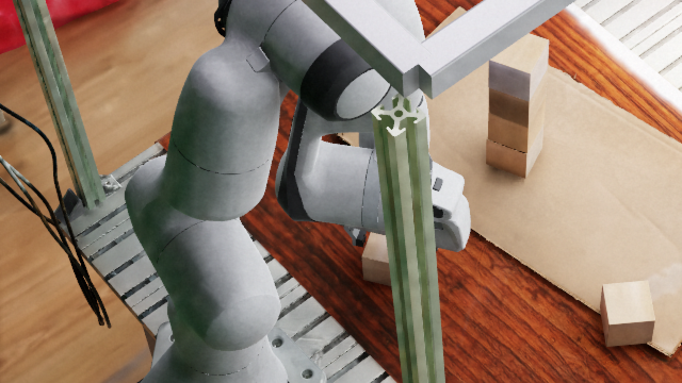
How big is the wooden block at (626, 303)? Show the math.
Physical span ≈ 8.3 cm
Endpoints: (624, 281), (630, 344)
Span in the image = √((630 − 624)² + (344 − 281)²) = 63 px
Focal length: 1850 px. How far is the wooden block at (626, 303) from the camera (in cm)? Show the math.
Distance from the camera = focal length × physical span / span in the image = 1850 × 8.3 / 63 = 243.7 cm
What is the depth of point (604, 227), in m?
2.50
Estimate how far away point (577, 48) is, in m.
2.68
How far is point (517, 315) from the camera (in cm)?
244.3
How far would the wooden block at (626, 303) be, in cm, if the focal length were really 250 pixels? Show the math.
Distance from the camera = focal length × physical span / span in the image = 250 × 8.3 / 63 = 32.9 cm
